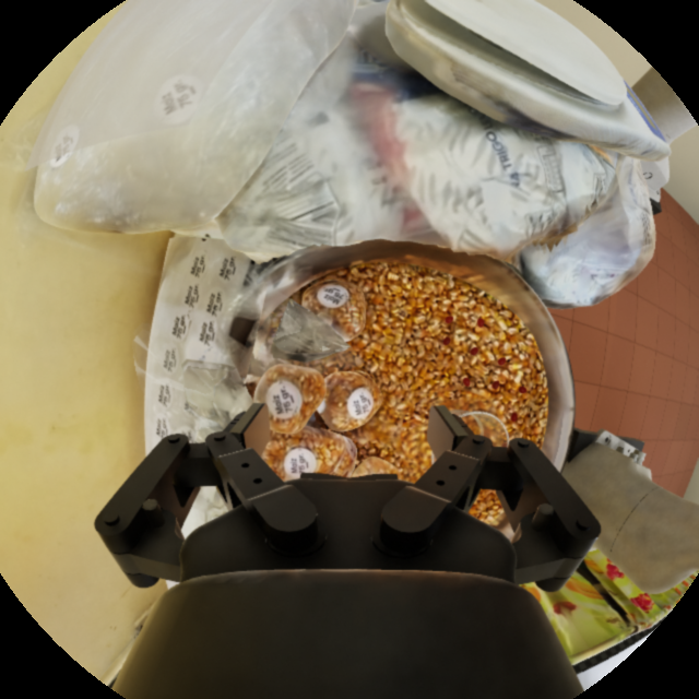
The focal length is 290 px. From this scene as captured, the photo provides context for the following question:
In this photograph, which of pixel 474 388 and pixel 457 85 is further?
pixel 474 388

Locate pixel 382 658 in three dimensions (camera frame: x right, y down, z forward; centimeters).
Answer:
(0.3, 2.7, 1.4)

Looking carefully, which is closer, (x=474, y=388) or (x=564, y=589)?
(x=474, y=388)

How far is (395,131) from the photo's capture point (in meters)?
0.138

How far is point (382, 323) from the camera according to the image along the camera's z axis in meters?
0.308

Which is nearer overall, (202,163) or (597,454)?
(202,163)

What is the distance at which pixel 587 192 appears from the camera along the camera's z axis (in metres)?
0.122

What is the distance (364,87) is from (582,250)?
0.238 metres

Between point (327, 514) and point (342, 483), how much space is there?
0.015m

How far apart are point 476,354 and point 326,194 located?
0.216 m

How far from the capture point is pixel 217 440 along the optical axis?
0.319ft

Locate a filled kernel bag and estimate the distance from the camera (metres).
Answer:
(272, 336), 0.244 metres

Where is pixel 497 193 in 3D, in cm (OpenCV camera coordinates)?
(8.9, -9.3, 13.8)

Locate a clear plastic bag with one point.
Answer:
(158, 99)

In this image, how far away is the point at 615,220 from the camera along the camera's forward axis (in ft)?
0.519

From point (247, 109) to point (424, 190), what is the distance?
0.113 meters

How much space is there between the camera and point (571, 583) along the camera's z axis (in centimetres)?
40.4

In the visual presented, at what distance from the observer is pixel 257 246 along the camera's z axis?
18.2cm

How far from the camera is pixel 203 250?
0.765 feet
